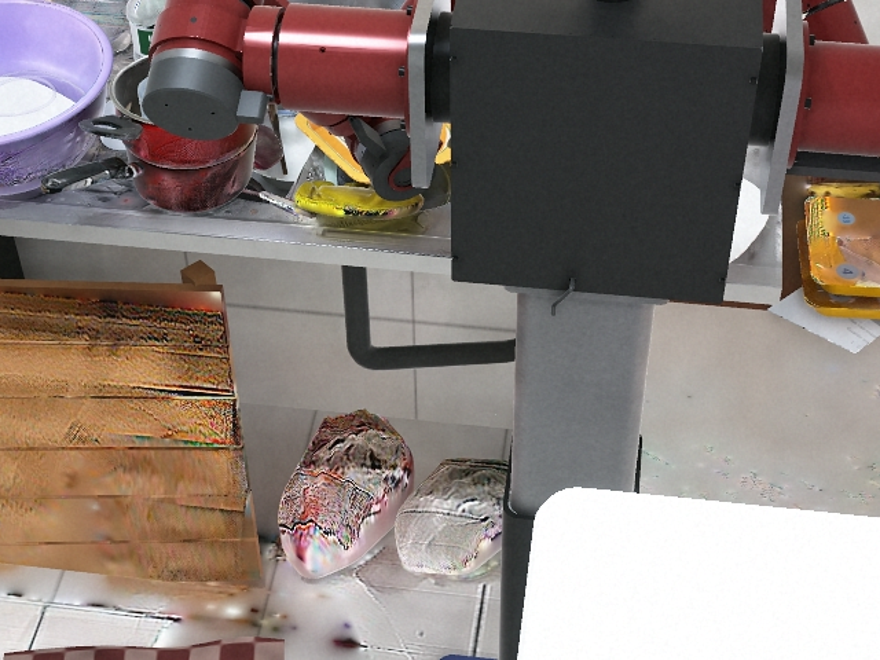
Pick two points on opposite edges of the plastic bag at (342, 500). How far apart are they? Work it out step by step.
True span ≈ 31.2 cm
Endpoints: (301, 575), (387, 419)
Apparent span = √((387 − 301)² + (575 − 419)²) = 178 px
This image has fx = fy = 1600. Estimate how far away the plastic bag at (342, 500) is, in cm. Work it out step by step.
Distance = focal length × true span / apparent span = 1600 × 31.2 / 178 = 280.4 cm
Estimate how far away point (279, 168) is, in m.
2.338
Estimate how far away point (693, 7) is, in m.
1.470
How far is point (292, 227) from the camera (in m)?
2.128
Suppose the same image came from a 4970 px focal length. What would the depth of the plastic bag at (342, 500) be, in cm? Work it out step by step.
Distance = focal length × true span / apparent span = 4970 × 31.2 / 178 = 871.1 cm
